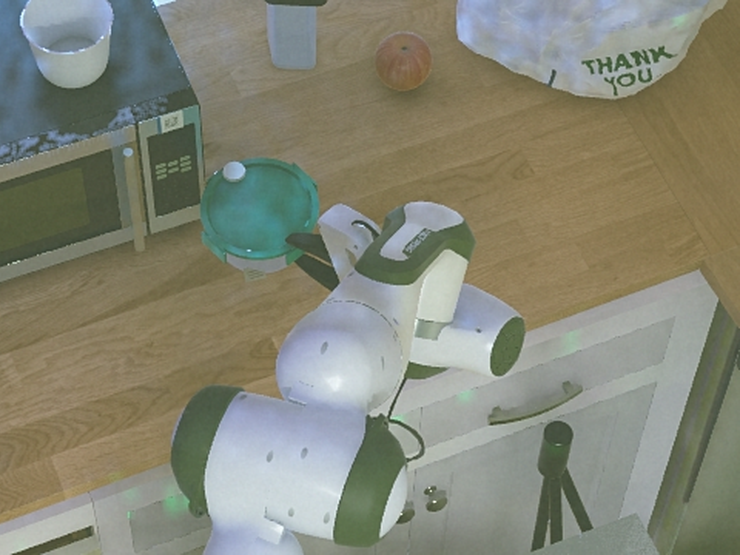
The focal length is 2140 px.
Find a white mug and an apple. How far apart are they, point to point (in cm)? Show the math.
White mug: at (79, 48), depth ≈ 253.5 cm
Apple: at (406, 67), depth ≈ 275.9 cm
Gap across the image ≈ 40.5 cm
Depth gap = 275.9 − 253.5 = 22.4 cm
Total distance = √(gap across the image² + depth gap²) = √(40.5² + 22.4²) = 46.3 cm
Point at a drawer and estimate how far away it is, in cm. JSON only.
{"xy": [554, 392], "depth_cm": 277.0}
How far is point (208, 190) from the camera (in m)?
2.57
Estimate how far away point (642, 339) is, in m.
2.74
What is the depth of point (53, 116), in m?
2.49
